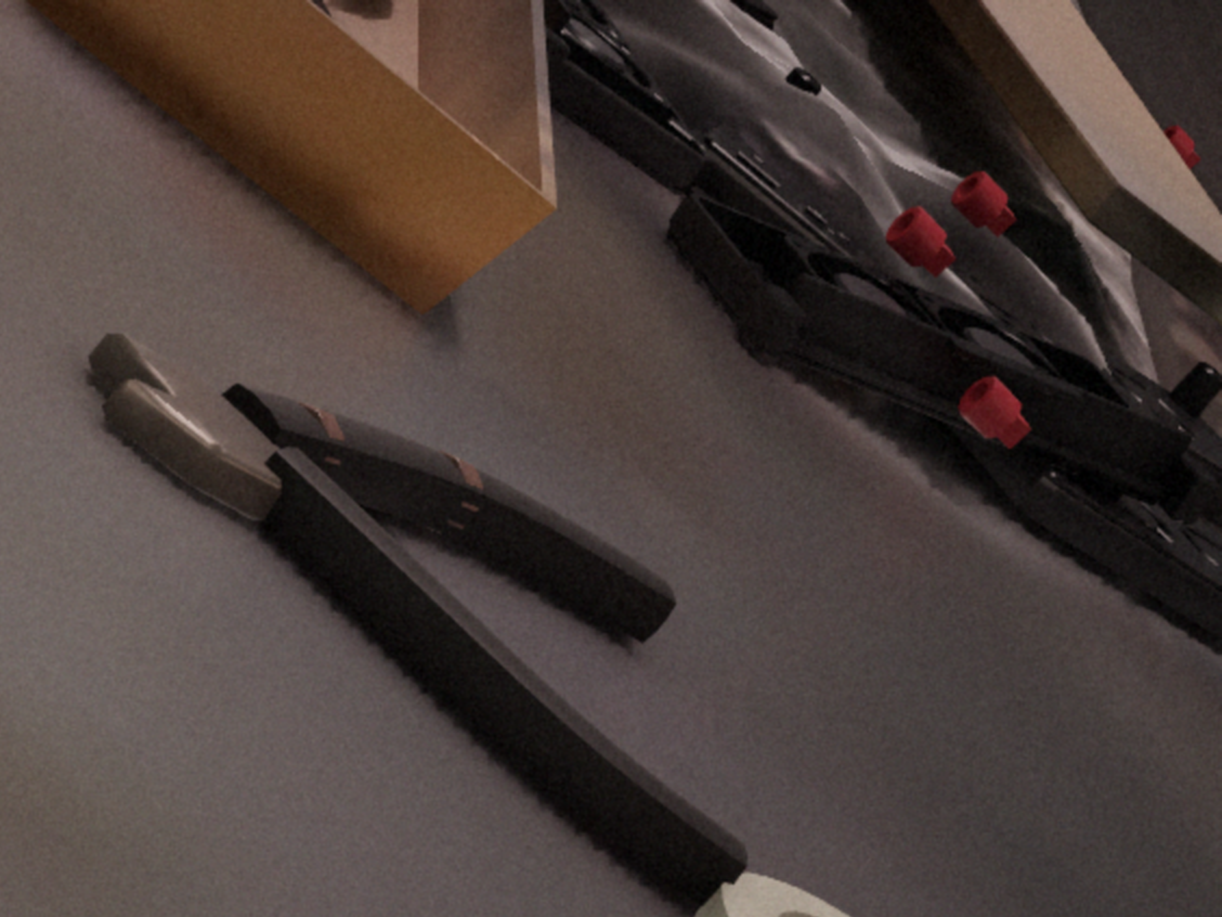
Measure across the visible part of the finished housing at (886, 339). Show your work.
True size ≈ 14.9 cm
Edges: (678, 252), (1213, 477)
Apparent size = sqrt((1213 - 678)^2 + (477 - 252)^2) = 580 px
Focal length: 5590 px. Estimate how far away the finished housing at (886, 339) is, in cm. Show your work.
Depth = focal length * true size / apparent size = 5590 * 14.9 / 580 = 143.6 cm
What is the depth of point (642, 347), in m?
1.220
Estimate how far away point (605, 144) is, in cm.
140.4
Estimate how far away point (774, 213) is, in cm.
142.9
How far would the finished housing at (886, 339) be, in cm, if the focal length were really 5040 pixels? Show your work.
Depth = focal length * true size / apparent size = 5040 * 14.9 / 580 = 129.5 cm
